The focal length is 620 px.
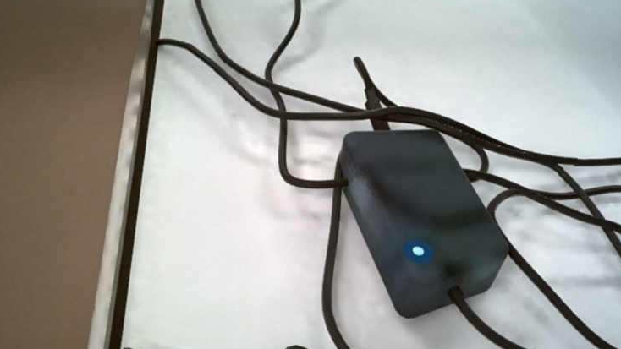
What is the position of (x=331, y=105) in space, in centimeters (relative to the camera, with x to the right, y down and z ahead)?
(1.1, -3.7, 33.3)

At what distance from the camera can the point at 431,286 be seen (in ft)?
0.815

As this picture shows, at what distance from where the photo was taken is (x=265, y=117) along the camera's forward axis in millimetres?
354

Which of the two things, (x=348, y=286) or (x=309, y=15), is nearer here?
(x=348, y=286)

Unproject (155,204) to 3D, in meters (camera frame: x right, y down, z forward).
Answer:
(-0.073, 0.014, 0.295)

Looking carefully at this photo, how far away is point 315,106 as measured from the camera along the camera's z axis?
36.8 centimetres

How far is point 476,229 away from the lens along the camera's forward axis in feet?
0.871

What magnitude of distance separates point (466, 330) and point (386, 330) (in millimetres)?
35

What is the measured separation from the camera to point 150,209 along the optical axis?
292 mm

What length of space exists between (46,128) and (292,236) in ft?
0.442

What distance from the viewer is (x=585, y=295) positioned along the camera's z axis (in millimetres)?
286

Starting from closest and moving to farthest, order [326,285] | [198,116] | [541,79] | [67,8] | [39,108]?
[326,285] → [39,108] → [198,116] → [67,8] → [541,79]

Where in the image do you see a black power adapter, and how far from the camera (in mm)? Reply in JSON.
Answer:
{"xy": [398, 185], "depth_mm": 280}

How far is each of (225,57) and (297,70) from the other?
0.046 m

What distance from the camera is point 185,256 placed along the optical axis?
0.900 feet

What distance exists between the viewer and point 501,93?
0.403 meters

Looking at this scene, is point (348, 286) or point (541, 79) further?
point (541, 79)

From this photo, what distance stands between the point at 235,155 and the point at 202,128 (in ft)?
0.092
